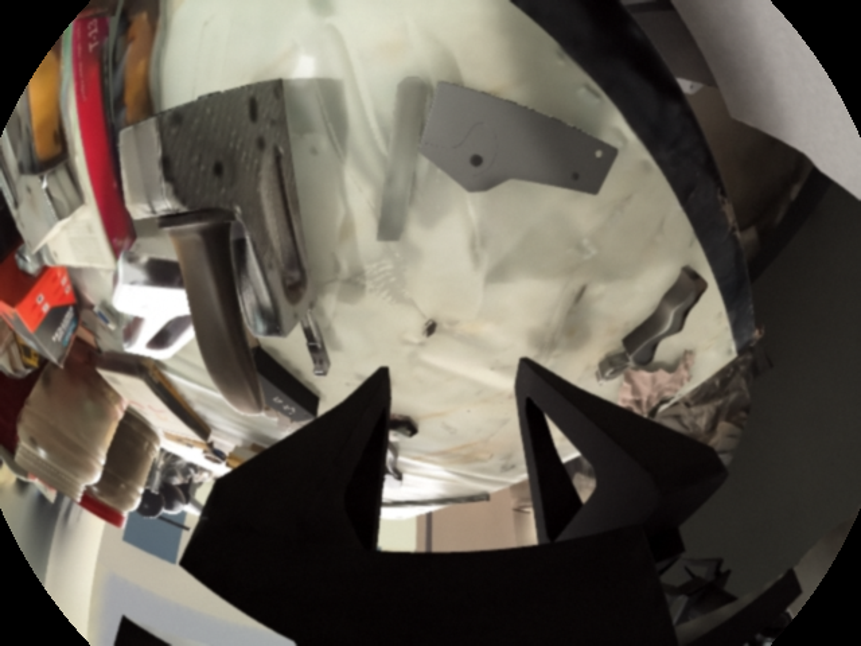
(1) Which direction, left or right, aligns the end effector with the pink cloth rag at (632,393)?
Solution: Easy: right.
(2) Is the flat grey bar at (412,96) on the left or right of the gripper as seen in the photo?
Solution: For the flat grey bar at (412,96), it's left.
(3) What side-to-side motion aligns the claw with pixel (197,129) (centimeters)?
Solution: 8.5 centimeters left, approximately.
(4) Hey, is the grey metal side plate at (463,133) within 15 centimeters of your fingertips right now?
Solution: Yes.
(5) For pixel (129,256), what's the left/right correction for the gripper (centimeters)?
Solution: That's 18.1 centimeters left.
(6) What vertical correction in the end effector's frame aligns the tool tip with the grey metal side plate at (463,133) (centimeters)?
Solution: Shift 8.3 centimeters up.
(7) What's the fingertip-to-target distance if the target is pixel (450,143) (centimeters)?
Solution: 10.1 centimeters, roughly.
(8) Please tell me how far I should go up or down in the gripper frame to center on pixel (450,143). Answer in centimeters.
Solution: You'd move 7.8 centimeters up.
